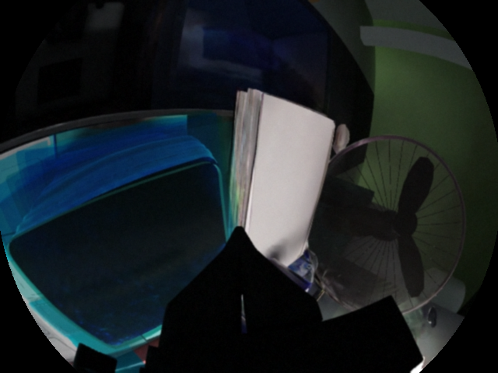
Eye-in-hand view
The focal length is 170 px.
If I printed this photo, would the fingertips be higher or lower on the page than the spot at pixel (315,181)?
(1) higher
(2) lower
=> 2
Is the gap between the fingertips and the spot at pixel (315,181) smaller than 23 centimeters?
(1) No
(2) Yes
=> 1
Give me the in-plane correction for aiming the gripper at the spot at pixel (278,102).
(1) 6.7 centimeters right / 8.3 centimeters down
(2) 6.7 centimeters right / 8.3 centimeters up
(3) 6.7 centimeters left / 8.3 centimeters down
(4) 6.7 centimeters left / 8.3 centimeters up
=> 2
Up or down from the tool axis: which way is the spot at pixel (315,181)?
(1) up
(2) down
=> 2
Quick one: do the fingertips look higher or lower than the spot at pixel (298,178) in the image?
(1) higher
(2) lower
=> 2
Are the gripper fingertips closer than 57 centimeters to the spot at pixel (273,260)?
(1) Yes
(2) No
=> 1
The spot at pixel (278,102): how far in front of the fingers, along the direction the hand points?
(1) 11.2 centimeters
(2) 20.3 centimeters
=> 2
